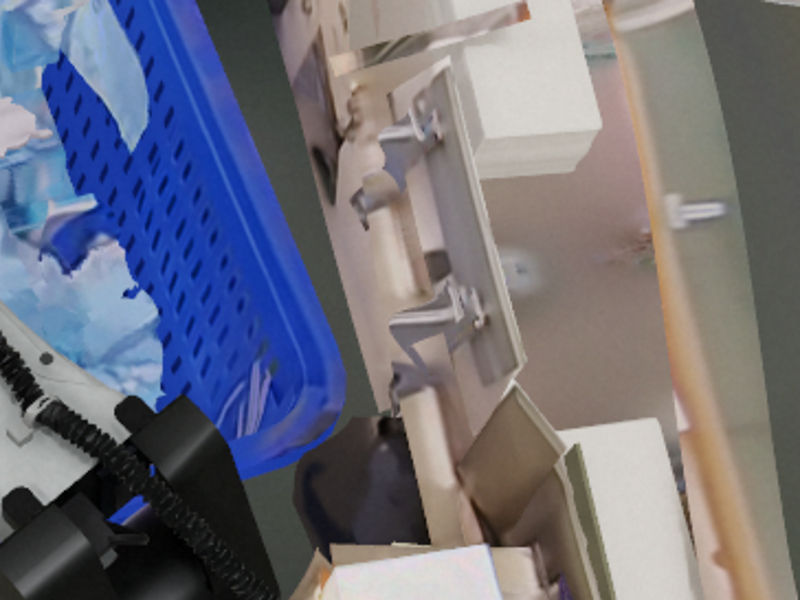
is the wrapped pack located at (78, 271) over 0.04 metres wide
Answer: yes
